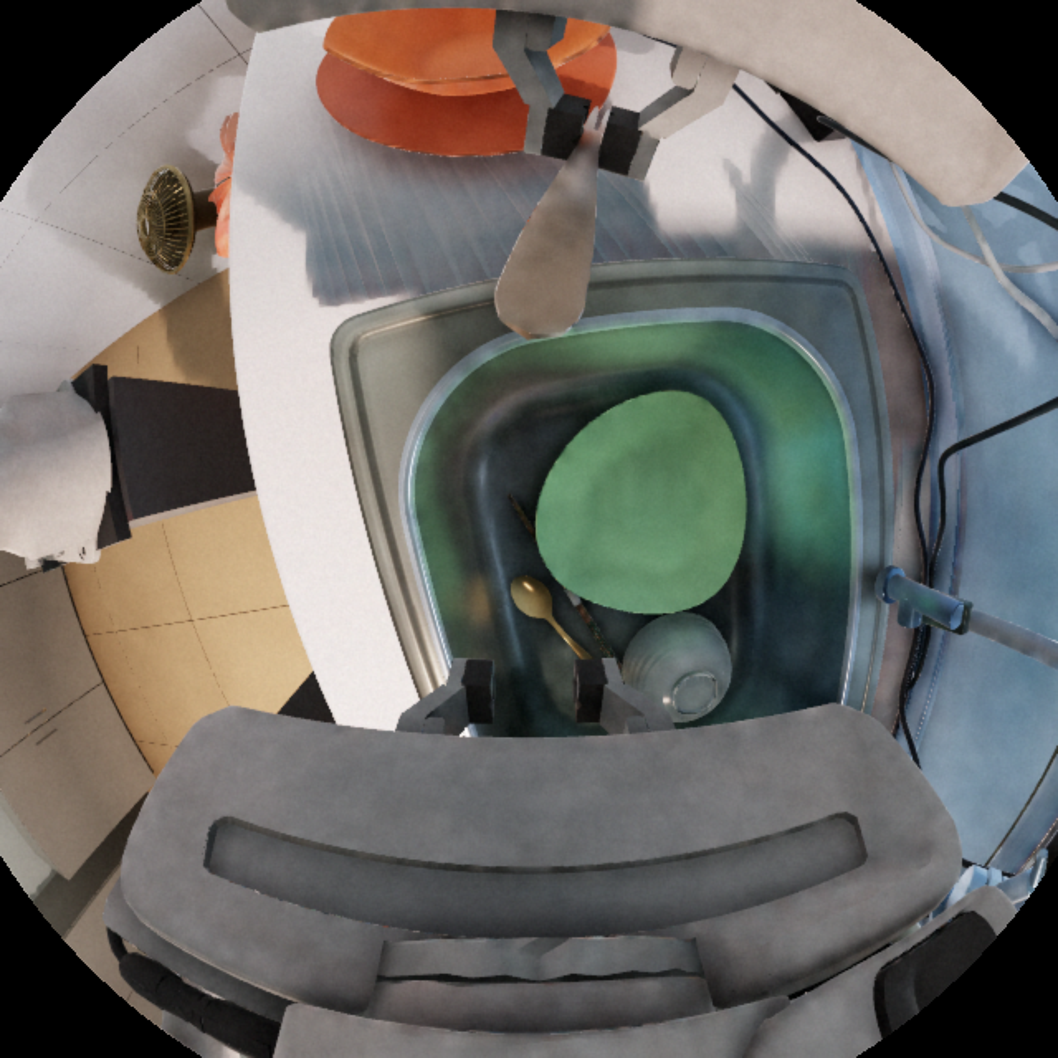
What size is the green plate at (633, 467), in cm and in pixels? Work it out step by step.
Actual size: about 22.8 cm
Edges: (640, 395), (640, 613)
Size in the image = 613 - 395 = 218 px
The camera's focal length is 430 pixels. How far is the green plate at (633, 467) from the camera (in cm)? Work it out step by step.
Depth = focal length * actual size / size in the image = 430 * 22.8 / 218 = 45.0 cm
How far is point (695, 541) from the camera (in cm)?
44.5
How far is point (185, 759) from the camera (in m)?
0.07
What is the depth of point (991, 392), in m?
0.19
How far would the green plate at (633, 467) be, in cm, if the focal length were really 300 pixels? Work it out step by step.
Depth = focal length * actual size / size in the image = 300 * 22.8 / 218 = 31.4 cm
